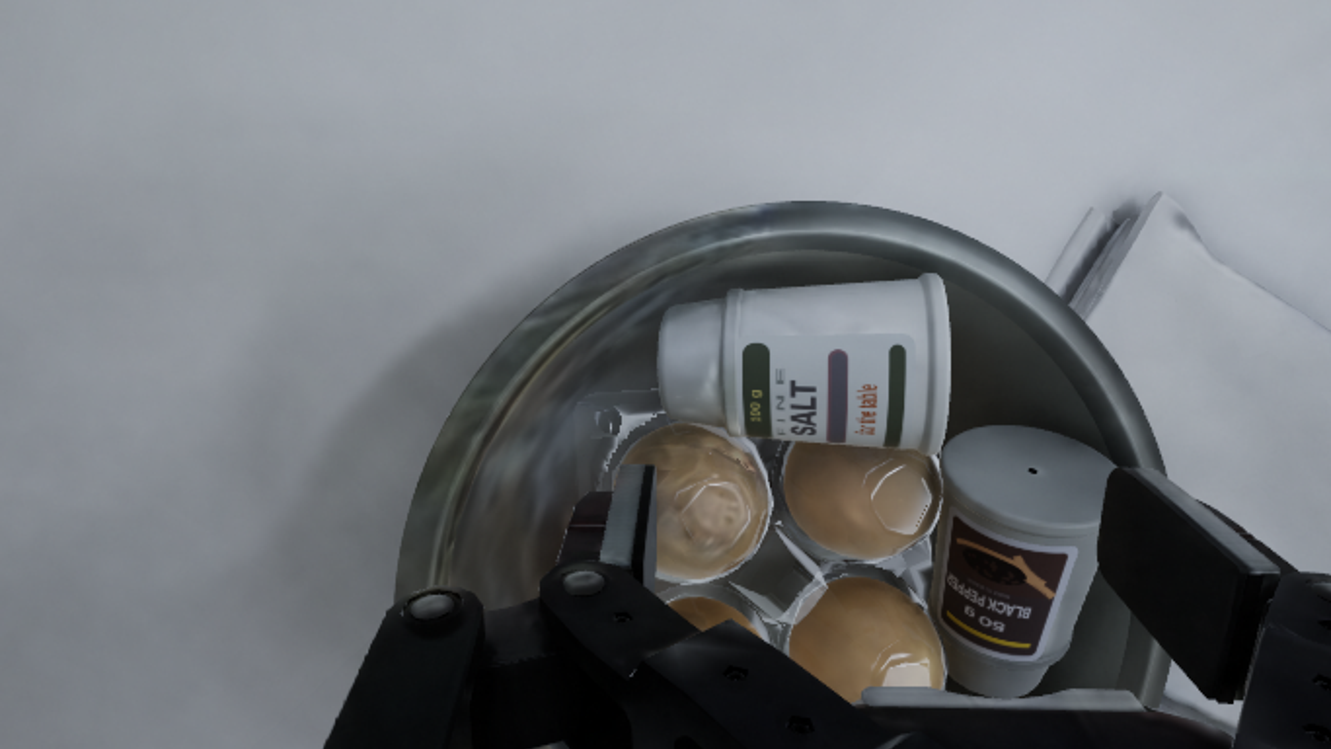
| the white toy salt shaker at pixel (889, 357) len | 6.8 centimetres |
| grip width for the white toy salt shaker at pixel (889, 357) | 3.7 centimetres |
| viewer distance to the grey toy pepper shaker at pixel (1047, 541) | 19.5 centimetres |
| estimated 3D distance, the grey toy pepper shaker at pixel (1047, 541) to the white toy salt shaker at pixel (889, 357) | 5.8 centimetres |
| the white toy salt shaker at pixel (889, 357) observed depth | 18.7 centimetres |
